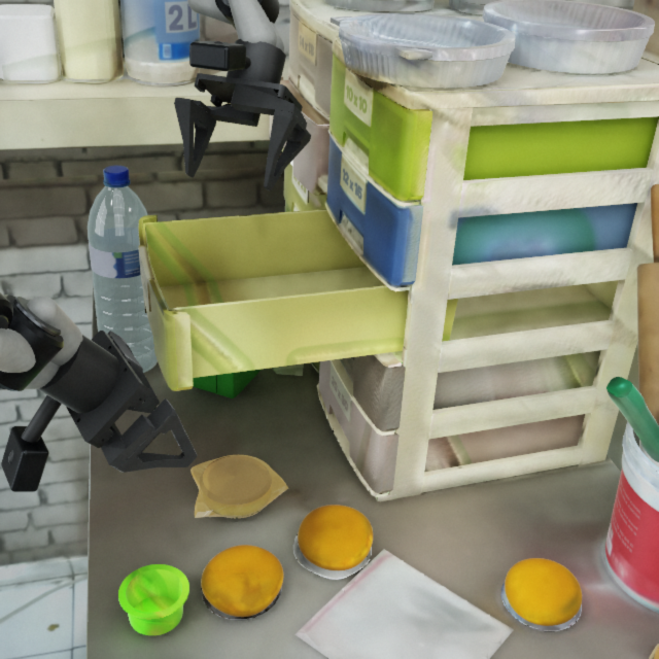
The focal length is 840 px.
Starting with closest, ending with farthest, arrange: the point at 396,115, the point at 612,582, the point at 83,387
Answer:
the point at 83,387
the point at 396,115
the point at 612,582

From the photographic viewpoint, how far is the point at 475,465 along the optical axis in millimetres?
1054

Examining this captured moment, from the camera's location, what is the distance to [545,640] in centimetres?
86.2

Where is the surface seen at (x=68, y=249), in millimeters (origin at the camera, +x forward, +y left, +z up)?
(1573, 491, 150)

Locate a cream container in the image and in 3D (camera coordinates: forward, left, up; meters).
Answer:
(81, 49), at (1.245, 0.369, 0.417)

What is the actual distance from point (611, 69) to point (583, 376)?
1.245ft

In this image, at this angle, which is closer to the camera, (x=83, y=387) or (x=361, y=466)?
(x=83, y=387)

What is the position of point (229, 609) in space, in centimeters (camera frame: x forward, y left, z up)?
(85.2, 10.2, -28.5)

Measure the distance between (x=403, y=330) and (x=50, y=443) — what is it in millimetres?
1109

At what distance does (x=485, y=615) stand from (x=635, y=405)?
12.53 inches

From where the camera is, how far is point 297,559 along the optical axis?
0.936m

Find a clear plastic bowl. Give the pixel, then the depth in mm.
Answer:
(407, 63), 771 mm

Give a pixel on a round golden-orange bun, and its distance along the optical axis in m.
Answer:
(244,587), 0.859 m

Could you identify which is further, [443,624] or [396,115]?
[443,624]

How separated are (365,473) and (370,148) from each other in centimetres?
40.3

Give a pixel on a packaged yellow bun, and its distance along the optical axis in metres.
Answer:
(232, 489), 0.984 metres

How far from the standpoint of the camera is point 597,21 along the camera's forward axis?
3.160ft

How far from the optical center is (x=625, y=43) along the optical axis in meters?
0.851

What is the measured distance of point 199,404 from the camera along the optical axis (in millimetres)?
1193

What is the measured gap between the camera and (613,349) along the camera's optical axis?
1.017 metres

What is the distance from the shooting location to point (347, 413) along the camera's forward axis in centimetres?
106.3
